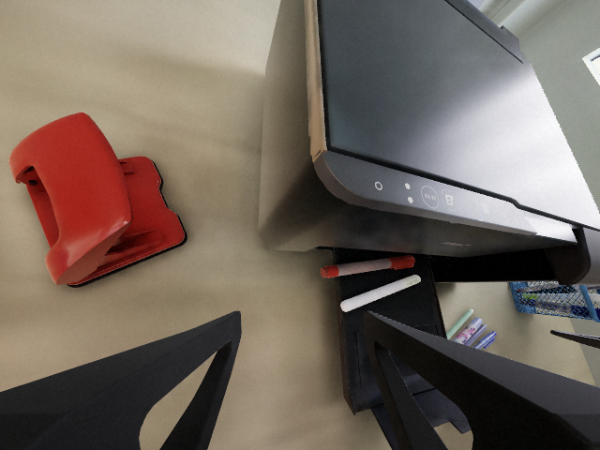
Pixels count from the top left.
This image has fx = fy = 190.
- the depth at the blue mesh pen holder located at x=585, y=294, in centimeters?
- 33 cm.
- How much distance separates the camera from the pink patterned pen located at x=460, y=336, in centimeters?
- It's 31 cm away.
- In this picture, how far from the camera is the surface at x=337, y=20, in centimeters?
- 12 cm.
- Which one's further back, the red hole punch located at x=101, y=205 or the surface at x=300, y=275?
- The farther one is the surface at x=300, y=275.
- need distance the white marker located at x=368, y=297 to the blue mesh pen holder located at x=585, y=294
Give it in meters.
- Close to 0.42 m.
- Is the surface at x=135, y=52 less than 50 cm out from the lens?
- Yep
